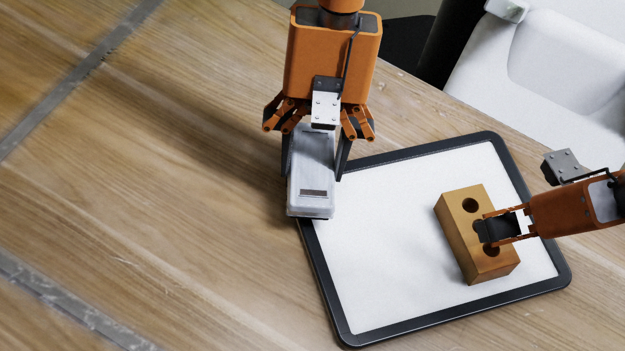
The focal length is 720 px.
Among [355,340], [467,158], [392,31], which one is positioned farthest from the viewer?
[392,31]

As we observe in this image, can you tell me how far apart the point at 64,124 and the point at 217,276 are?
0.854ft

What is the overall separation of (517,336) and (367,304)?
0.17m

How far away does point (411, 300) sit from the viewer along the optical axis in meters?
0.77

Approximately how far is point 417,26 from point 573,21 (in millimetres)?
584

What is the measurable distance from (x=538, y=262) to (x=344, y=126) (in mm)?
281

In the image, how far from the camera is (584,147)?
1.16 m

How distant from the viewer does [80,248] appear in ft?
2.51

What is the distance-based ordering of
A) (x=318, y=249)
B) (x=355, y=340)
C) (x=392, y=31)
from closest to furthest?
(x=355, y=340) → (x=318, y=249) → (x=392, y=31)

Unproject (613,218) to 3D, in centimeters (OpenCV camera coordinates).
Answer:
(22.9, 3.3, 54.7)

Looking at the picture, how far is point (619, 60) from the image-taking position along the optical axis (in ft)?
3.53

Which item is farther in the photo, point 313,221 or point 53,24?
point 53,24

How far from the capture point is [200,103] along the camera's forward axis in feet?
2.88

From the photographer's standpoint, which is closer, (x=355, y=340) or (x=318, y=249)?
(x=355, y=340)

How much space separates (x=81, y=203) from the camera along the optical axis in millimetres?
791

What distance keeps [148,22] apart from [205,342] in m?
0.43

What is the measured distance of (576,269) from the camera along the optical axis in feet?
2.70

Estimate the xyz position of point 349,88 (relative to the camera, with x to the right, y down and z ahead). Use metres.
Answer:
(0.036, -0.084, 0.690)

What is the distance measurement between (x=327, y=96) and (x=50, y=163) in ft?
1.11

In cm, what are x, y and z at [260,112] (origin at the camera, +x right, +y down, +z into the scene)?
(-6.3, -7.7, 88.1)

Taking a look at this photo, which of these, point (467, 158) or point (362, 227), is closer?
point (362, 227)

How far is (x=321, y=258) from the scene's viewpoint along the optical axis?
0.78 metres

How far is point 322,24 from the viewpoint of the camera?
64.9cm
